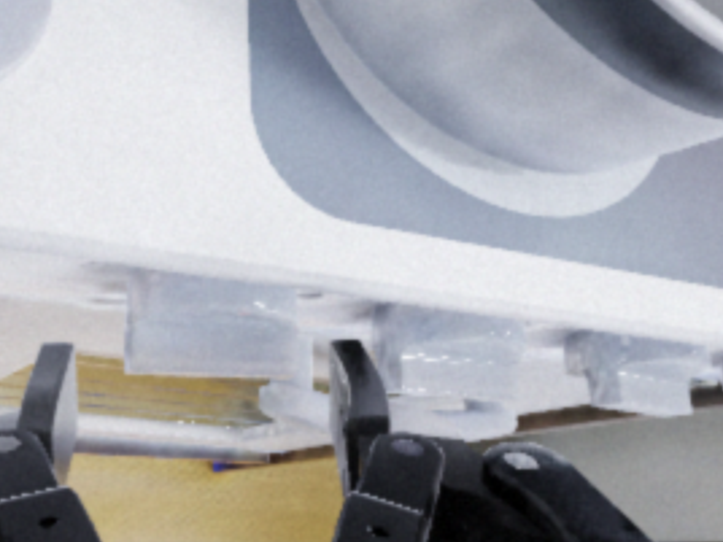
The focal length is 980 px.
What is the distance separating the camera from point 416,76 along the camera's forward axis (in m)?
0.176

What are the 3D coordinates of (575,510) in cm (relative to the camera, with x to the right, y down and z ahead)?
(3.0, 3.4, 15.6)

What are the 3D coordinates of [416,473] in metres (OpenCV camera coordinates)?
(0.008, 0.031, 0.163)

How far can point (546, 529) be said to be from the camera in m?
0.156

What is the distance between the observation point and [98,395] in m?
0.476

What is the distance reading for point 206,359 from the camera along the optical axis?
215mm

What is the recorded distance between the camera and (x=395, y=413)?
18.8 centimetres

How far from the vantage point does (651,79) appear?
16.0cm

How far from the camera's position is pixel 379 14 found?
6.70 inches

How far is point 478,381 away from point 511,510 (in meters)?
0.097

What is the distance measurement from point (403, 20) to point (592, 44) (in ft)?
0.103

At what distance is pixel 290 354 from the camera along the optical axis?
0.731ft

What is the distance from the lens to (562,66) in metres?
0.162

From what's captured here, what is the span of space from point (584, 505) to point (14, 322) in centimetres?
19.6

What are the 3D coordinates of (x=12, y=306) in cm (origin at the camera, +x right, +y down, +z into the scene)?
(-10.2, 1.1, 27.6)
